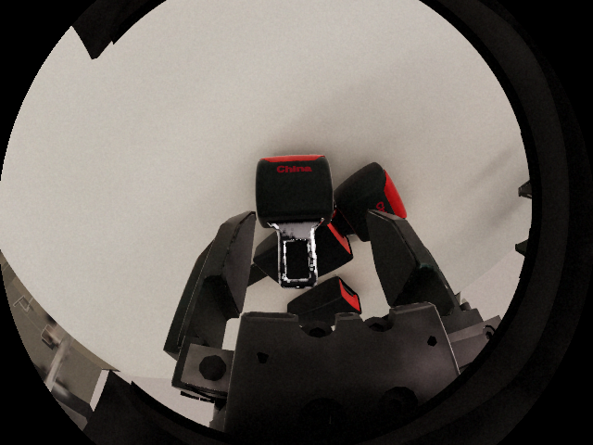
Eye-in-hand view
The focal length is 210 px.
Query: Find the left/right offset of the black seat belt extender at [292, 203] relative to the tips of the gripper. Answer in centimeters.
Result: Left by 1.2 centimetres
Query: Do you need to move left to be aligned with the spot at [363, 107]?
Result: No
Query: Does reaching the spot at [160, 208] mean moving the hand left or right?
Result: Left
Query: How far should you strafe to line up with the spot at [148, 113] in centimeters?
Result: Left by 13.0 centimetres
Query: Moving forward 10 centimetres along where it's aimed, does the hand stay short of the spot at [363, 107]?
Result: No
